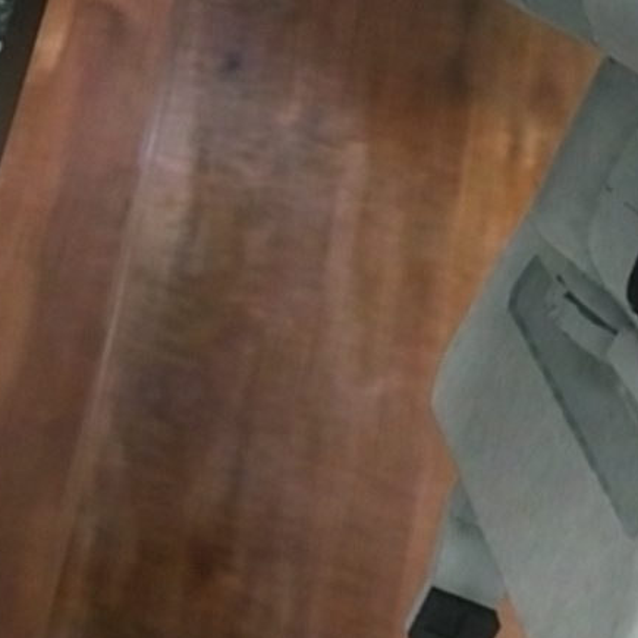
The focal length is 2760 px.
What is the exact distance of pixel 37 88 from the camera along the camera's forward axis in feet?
3.133

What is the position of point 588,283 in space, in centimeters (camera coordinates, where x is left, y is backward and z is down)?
(-5.8, -59.8, -0.8)

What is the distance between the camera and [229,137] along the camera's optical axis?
958 millimetres

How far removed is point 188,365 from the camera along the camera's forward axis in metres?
0.874

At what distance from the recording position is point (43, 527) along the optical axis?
81.3cm

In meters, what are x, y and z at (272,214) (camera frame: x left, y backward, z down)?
(0.016, -0.934, -0.035)

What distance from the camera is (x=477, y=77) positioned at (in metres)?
1.012

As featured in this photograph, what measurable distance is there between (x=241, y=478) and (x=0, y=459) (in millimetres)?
74

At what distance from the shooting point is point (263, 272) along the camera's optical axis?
913mm

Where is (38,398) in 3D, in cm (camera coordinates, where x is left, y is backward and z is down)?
(8.6, -85.0, 2.4)

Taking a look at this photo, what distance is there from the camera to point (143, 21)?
994 mm

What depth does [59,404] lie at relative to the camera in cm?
85.0

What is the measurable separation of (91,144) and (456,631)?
0.313 meters

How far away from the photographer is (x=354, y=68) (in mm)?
1000

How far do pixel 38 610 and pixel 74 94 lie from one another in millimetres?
233

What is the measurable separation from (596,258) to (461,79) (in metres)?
0.440
